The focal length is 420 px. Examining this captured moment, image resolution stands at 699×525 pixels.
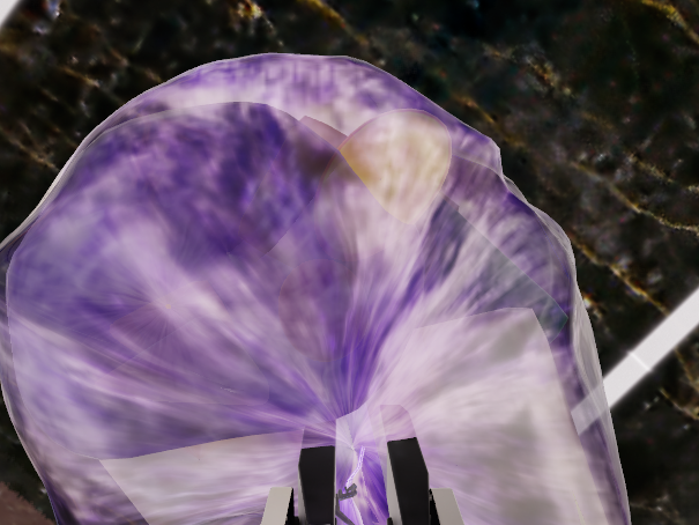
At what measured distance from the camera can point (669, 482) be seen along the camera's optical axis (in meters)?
0.278

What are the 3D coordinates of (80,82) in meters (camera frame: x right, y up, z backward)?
(-0.153, 0.102, -0.238)

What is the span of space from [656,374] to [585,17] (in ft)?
0.711

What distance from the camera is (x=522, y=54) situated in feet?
0.788

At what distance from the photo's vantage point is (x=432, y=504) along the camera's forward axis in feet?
0.310

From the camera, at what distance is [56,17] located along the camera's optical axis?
23.3 cm

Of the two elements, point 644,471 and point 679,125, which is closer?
point 679,125

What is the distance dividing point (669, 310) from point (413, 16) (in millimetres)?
232

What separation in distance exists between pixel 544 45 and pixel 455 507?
0.245 metres

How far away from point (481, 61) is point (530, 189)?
0.078m

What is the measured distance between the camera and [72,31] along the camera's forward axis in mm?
234

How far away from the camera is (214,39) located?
236 mm

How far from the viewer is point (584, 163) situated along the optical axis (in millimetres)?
249

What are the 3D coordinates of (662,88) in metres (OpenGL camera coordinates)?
(0.178, 0.099, -0.244)

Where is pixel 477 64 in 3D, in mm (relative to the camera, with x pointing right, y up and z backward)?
(72, 112, -240)

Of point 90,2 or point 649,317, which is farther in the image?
point 649,317

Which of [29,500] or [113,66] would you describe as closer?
[113,66]

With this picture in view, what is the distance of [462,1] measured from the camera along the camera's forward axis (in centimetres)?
23.6

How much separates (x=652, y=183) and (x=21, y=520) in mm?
450

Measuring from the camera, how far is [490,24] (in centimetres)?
23.8

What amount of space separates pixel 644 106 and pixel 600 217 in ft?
0.218
